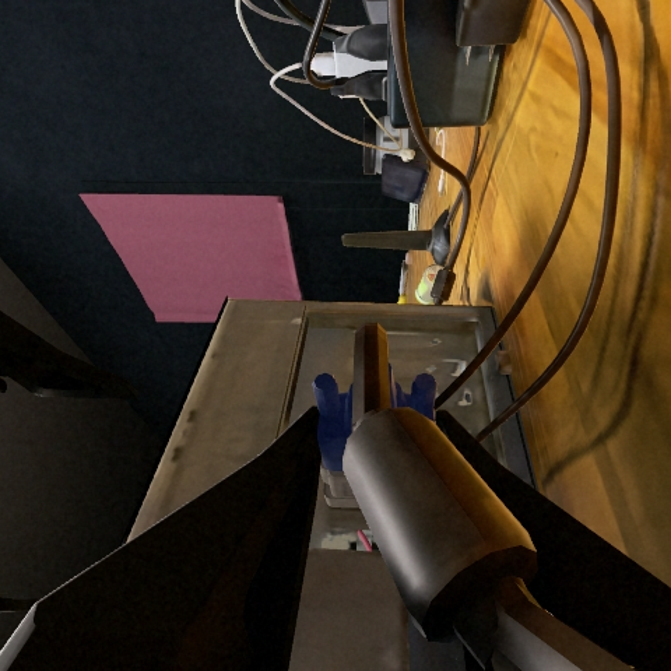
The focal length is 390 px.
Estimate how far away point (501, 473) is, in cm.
7.5
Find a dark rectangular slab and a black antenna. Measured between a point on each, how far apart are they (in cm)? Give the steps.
Dark rectangular slab: pixel (407, 188), depth ≈ 70.5 cm
Black antenna: pixel (427, 238), depth ≈ 45.0 cm
Offset across the image ≈ 15.4 cm
Depth offset = 70.5 − 45.0 = 25.5 cm
Straight-line distance = √(offset across the image² + depth offset²) = √(15.4² + 25.5²) = 29.8 cm
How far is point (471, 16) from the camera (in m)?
0.195
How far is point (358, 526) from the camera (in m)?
0.181
